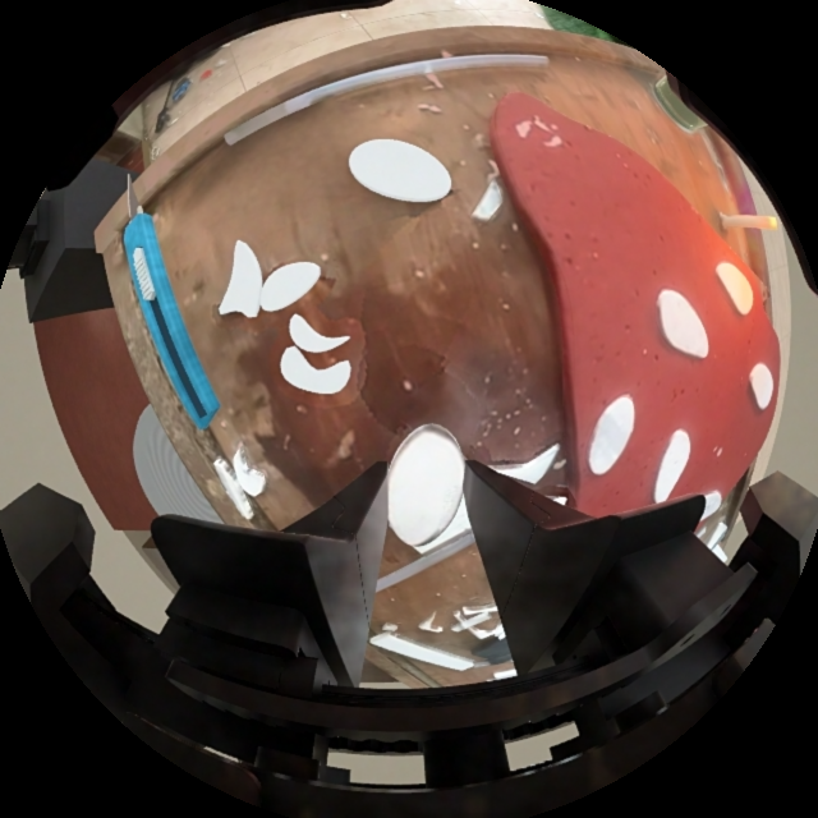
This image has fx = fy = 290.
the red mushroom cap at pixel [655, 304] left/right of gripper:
Right
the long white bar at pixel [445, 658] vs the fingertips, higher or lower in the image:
Lower
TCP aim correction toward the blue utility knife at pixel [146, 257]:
Left 15.4 centimeters, then up 10.6 centimeters
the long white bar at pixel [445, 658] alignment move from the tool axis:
Right 3.7 centimeters, then down 28.4 centimeters
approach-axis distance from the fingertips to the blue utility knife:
3.5 centimeters
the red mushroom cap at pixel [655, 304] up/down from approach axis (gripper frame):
Up 7.5 centimeters
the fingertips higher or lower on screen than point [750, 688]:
Higher
